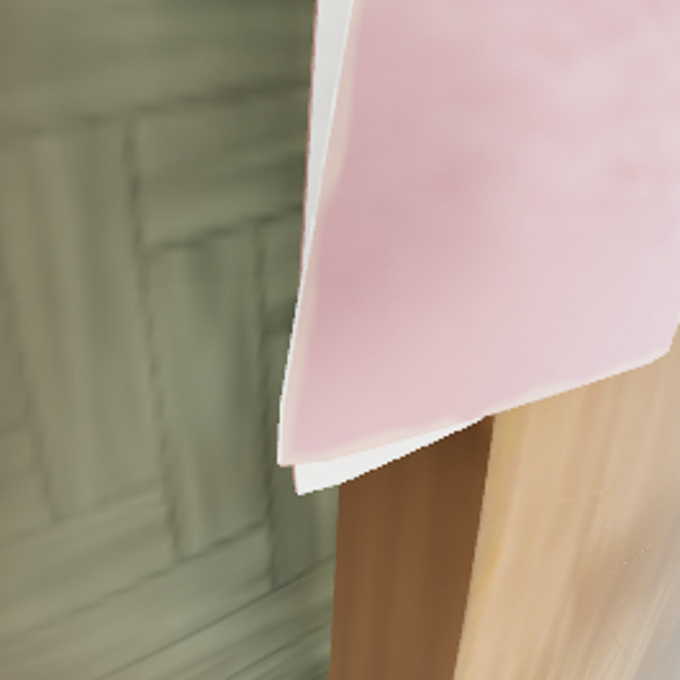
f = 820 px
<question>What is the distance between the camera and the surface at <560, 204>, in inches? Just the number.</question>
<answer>4.0</answer>
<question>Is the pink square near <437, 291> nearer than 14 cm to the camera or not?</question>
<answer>yep</answer>
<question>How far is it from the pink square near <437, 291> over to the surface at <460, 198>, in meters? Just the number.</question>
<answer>0.011</answer>
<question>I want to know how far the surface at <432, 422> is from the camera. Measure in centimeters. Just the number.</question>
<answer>10.2</answer>
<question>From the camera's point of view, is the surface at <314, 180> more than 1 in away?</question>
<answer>yep</answer>
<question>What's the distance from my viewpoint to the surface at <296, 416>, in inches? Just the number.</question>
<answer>3.4</answer>
